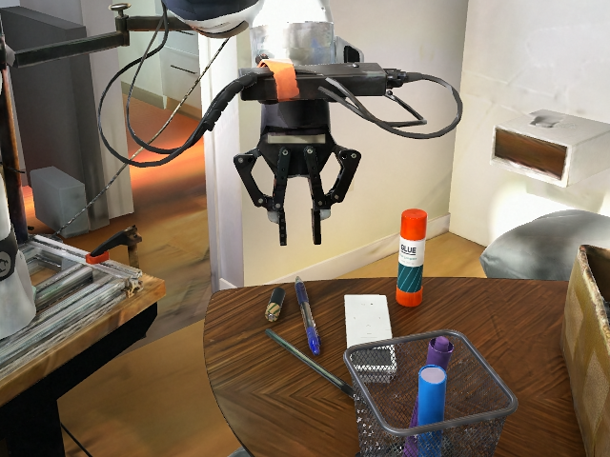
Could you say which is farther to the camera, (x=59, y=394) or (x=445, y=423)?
(x=59, y=394)

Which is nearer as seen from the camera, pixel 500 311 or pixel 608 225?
pixel 500 311

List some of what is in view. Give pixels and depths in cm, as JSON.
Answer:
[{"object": "glue stick", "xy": [405, 295], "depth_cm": 78.6}, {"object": "blue marker", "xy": [437, 384], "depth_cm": 48.2}, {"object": "mesh pen holder", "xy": [510, 396], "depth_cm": 50.4}]

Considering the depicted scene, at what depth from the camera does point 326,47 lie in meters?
0.745

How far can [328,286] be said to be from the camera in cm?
83.1

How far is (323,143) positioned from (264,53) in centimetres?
11.1

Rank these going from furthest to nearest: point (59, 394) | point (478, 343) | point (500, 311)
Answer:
point (59, 394)
point (500, 311)
point (478, 343)

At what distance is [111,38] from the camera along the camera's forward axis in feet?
4.606

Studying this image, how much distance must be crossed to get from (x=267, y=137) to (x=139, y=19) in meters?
0.770

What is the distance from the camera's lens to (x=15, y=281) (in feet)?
3.424

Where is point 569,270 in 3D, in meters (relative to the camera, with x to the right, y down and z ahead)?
(0.466, 0.075, 1.316)

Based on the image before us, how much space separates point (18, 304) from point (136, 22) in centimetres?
63.4

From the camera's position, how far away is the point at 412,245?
0.758 meters

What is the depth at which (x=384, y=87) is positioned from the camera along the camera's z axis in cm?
68.5

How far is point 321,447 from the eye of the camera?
60.2cm

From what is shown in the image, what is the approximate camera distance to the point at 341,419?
2.077 ft

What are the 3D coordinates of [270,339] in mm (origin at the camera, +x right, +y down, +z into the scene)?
(-35, 111, 738)

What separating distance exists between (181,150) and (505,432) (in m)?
0.369
